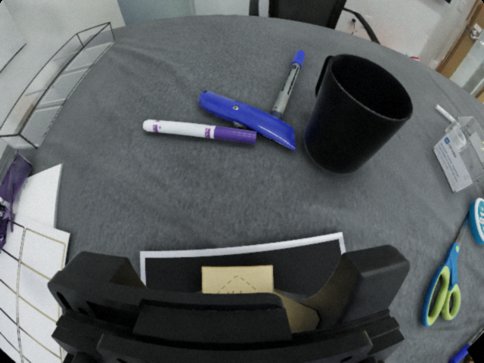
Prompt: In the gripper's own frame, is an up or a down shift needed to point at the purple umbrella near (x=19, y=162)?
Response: up

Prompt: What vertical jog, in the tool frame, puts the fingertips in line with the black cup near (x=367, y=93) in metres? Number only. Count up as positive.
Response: +0.160

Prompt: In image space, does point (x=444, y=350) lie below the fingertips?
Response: yes

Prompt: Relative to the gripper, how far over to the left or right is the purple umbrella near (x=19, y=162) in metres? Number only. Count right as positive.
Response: -0.330

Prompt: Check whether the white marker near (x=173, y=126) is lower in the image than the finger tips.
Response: no

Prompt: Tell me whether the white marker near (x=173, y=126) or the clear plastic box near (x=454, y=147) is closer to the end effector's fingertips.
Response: white marker

